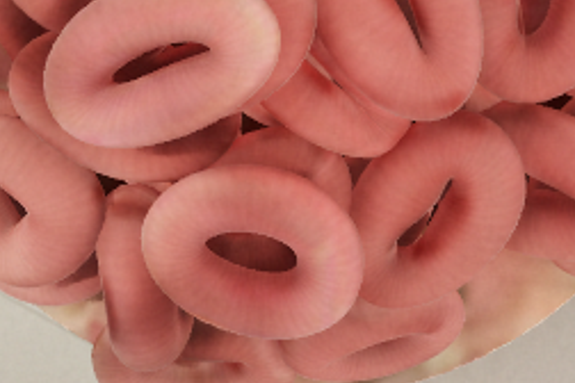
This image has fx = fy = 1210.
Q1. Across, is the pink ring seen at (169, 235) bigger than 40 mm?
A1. no

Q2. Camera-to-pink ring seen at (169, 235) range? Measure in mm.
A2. The pink ring seen at (169, 235) is at a depth of 141 mm.

